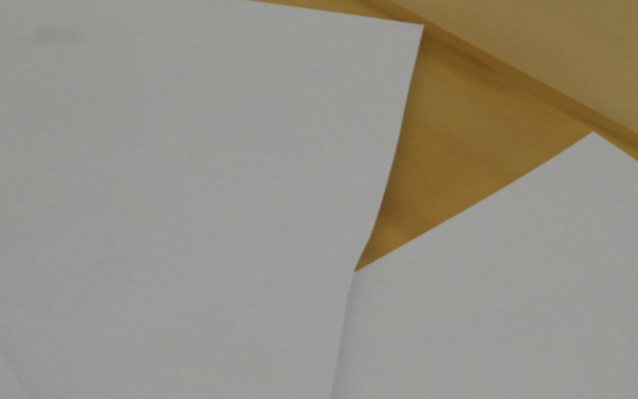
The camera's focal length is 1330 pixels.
<question>Tell me which of the spot at pixel [486, 109] and the white sheet located at [137, 276] is more distant from the lens. Tell me briefly.</question>
<answer>The spot at pixel [486, 109], by depth.</answer>
<question>Give the depth of the spot at pixel [406, 278] relative to the camera. Round it. Tell me briefly.</question>
<answer>Somewhere near 44 centimeters.</answer>
<question>Which one is deeper in the image, the spot at pixel [118, 325] or the spot at pixel [515, 106]? Tell me briefly.</question>
<answer>My answer is the spot at pixel [515, 106].</answer>
<question>How far back from the lens is the spot at pixel [328, 239]? Round it. Tell me briefly.</question>
<answer>45 centimeters or so.</answer>
